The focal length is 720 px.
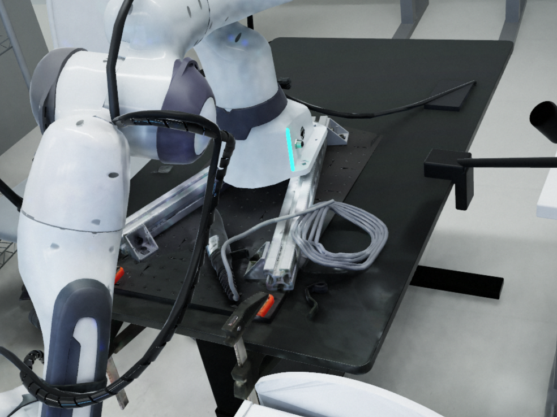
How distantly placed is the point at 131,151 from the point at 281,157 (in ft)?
1.306

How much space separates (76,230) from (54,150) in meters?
0.085

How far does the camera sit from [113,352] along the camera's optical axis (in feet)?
3.743

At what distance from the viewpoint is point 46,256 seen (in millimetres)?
737

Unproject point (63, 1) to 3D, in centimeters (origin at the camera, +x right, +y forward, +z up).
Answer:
(-58.8, 197.0, 56.5)

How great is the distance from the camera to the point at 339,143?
135.8 centimetres

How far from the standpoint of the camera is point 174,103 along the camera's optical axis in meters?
0.786

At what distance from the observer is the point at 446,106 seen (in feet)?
4.589

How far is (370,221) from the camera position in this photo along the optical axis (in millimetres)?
1139

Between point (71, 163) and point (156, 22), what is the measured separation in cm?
19.4

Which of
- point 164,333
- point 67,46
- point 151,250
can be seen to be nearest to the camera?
point 164,333

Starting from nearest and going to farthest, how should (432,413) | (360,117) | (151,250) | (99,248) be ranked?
(432,413), (99,248), (151,250), (360,117)

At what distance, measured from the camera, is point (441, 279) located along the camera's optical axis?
1.999 meters

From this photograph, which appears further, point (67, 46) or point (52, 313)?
point (67, 46)

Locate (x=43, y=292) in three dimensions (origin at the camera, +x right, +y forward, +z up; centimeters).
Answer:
(-23.8, 73.3, -8.5)

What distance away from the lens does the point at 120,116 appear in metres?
0.750

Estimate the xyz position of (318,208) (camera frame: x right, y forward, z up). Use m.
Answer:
(0.061, 1.099, 0.000)

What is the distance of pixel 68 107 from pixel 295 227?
39.5 cm

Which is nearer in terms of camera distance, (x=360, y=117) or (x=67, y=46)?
(x=360, y=117)

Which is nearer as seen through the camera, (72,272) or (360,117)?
(72,272)

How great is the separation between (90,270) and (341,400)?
0.288 m

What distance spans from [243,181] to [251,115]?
120 millimetres

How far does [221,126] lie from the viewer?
1162mm
